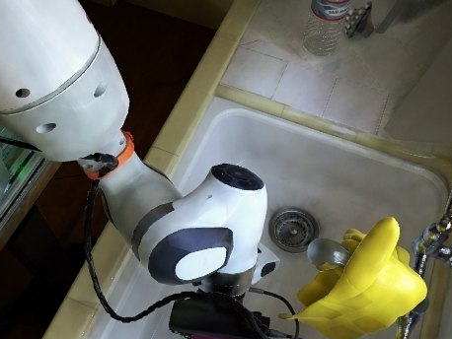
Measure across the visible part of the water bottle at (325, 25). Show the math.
Physical size ~ 6.9 cm
Edge pixels: (307, 22), (341, 29)
Size in pixels = sqrt((341 - 307)**2 + (29 - 22)**2) = 35 px
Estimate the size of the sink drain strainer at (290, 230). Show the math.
Physical size ~ 7.8 cm
Edge pixels: (275, 230), (311, 230)
Size in pixels = 311 - 275 = 36 px
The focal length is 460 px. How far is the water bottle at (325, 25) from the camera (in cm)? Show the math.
Distance from the camera = focal length * physical size / size in pixels = 460 * 6.9 / 35 = 90.7 cm
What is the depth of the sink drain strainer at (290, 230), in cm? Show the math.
Distance from the camera = focal length * physical size / size in pixels = 460 * 7.8 / 36 = 99.7 cm
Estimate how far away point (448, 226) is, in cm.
58.5
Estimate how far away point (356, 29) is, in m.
0.963
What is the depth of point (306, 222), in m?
1.006
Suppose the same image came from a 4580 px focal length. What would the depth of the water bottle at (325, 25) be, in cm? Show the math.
Distance from the camera = focal length * physical size / size in pixels = 4580 * 6.9 / 35 = 902.9 cm
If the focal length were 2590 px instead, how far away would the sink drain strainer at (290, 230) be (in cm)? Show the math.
Distance from the camera = focal length * physical size / size in pixels = 2590 * 7.8 / 36 = 561.2 cm
